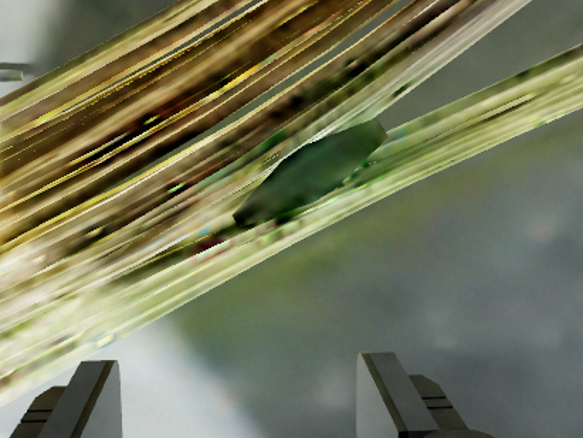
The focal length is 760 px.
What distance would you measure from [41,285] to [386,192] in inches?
4.00

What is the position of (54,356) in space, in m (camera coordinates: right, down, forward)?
(-0.071, 0.041, 0.230)

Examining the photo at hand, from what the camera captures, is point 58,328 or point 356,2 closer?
point 356,2

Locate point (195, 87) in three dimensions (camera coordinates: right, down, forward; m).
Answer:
(-0.025, -0.034, 0.194)

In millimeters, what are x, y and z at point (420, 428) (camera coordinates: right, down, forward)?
(20, 32, 120)

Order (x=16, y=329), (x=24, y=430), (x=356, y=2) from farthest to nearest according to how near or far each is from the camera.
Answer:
(x=16, y=329) > (x=356, y=2) > (x=24, y=430)

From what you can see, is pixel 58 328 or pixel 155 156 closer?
pixel 155 156

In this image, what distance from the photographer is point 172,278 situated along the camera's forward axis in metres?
0.222

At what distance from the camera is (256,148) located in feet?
0.685

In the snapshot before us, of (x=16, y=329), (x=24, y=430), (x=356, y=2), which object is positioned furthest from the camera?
(x=16, y=329)

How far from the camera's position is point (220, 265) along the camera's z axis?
224 millimetres

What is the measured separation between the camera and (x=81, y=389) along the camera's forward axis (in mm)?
135

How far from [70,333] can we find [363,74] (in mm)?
115

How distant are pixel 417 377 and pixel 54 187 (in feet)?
0.360

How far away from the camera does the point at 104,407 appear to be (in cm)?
13.7

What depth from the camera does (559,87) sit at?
0.210 meters

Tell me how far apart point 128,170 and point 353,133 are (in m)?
0.060

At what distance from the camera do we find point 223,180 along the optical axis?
21.0 cm

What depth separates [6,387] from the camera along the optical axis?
23.2cm

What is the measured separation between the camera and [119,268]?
0.712 ft

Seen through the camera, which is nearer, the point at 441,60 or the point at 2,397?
the point at 441,60

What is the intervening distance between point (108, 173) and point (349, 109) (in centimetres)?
6.6

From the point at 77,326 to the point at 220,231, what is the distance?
52 millimetres
